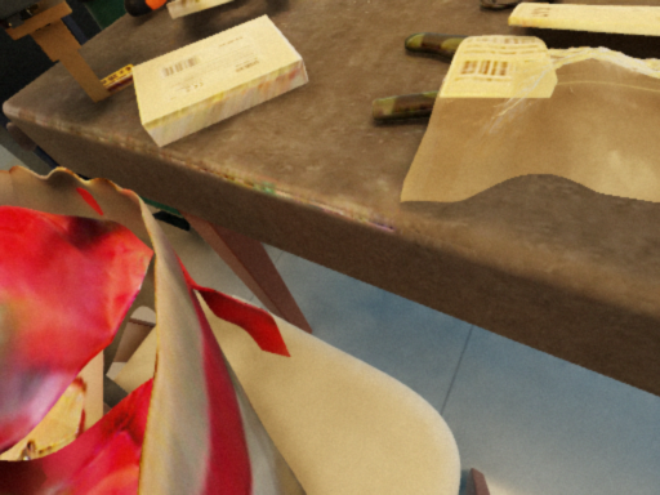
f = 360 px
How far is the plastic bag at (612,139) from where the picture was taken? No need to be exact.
11 cm

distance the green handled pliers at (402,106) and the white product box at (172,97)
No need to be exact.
15 cm

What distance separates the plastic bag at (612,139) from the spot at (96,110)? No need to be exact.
34 cm

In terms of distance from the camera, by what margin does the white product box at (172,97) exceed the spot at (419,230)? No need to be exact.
7 cm

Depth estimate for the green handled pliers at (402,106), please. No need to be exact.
20 cm

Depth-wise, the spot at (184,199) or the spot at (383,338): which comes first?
the spot at (184,199)

